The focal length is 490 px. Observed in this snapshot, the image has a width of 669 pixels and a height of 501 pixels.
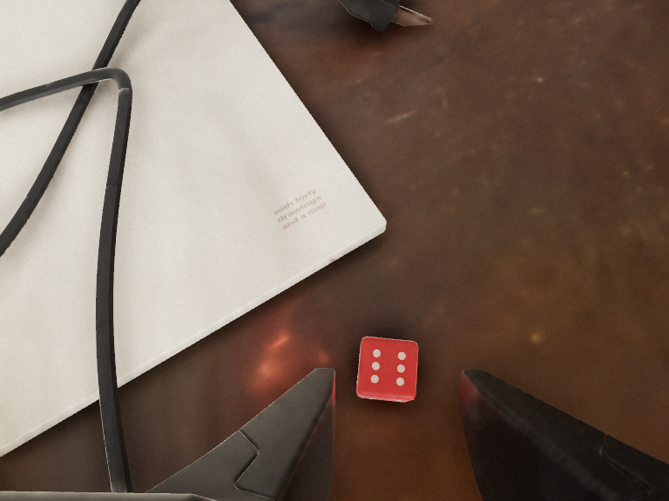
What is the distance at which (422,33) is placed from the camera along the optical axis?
167mm

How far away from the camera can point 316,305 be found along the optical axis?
0.448 feet

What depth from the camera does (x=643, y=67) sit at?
6.28 inches

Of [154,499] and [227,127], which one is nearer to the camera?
[154,499]

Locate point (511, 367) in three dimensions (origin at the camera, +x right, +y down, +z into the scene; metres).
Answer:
(0.047, 0.031, 0.130)

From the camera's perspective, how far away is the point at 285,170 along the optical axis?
143 millimetres

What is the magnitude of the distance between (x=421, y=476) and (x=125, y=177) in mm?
116

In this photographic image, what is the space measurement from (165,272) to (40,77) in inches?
3.21

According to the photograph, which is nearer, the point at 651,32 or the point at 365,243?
the point at 365,243

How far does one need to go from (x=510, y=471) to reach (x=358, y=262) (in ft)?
0.244

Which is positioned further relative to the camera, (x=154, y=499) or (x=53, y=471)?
(x=53, y=471)

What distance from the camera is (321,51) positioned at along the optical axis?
0.544ft

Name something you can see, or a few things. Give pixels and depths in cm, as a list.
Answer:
- black cable (105, 289): 11.0 cm
- red die (384, 375): 11.6 cm

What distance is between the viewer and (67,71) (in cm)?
15.8

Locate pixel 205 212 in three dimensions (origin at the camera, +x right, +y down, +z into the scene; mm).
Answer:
(-37, -11, 140)

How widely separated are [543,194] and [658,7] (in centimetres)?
8.6

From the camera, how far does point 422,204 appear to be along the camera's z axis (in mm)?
146

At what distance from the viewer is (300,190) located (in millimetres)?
141
